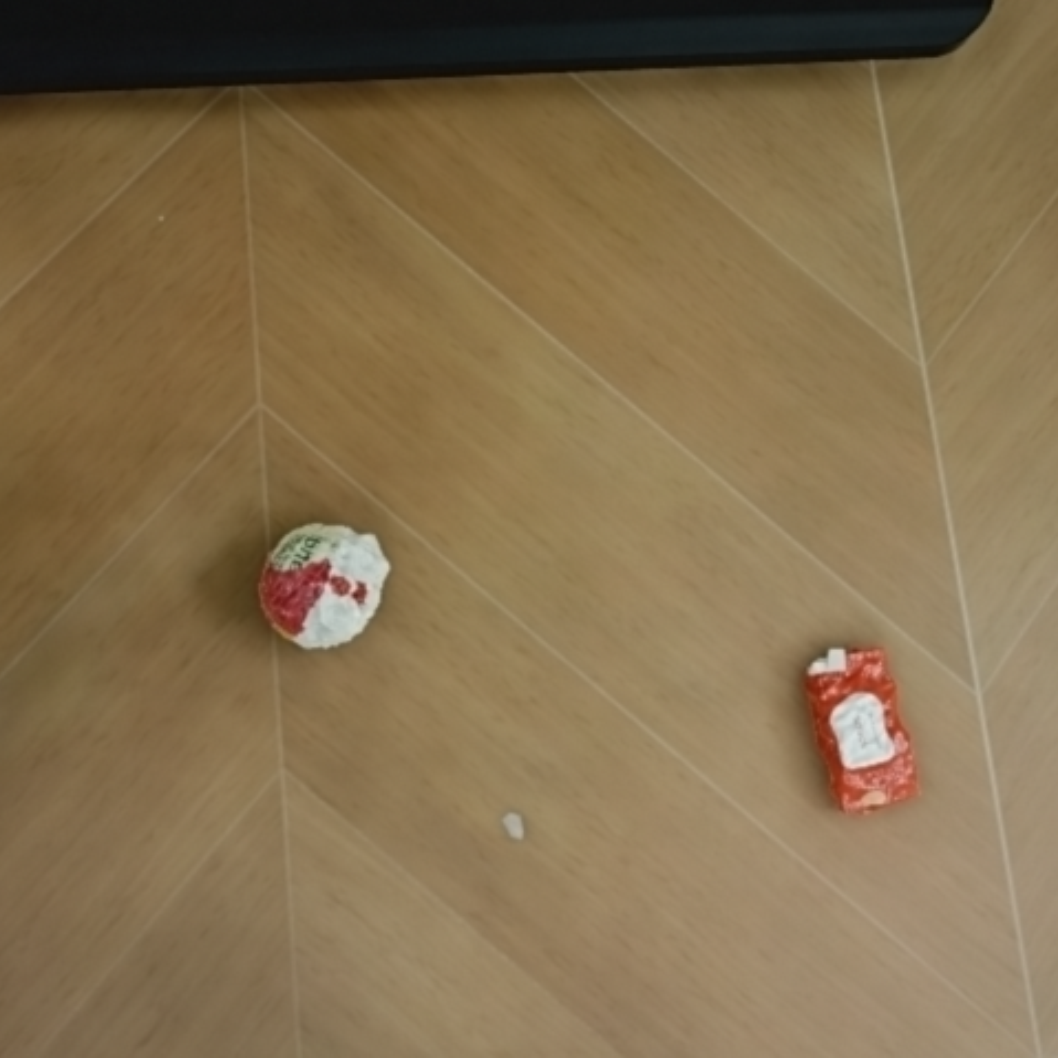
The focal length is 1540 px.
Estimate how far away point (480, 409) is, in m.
0.886
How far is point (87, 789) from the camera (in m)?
0.793
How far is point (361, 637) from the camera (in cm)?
84.0
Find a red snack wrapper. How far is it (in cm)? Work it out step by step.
Position in the image: (877, 765)
Opposite edges: (841, 649), (881, 808)
Span in the image = sqrt((881 - 841)^2 + (808 - 649)^2) = 164 px
Real span: about 8.9 cm
Depth = focal length * real span / span in the image = 1540 * 8.9 / 164 = 83.6 cm
